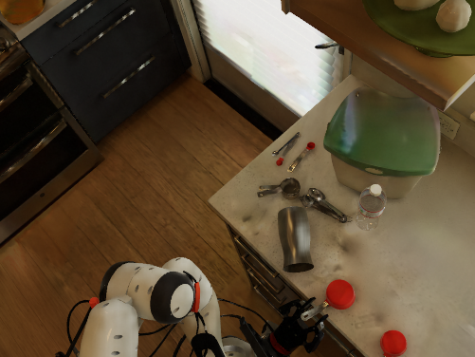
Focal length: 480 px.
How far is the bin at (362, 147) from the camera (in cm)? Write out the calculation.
True size ≈ 27.3 cm
Edge pixels: (326, 130), (438, 155)
Apparent size = √((438 − 326)² + (155 − 130)²) = 115 px
Depth = focal length × true size / apparent size = 480 × 27.3 / 115 = 113.9 cm
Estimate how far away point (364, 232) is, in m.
1.297
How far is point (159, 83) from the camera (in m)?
2.616
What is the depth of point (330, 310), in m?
1.213
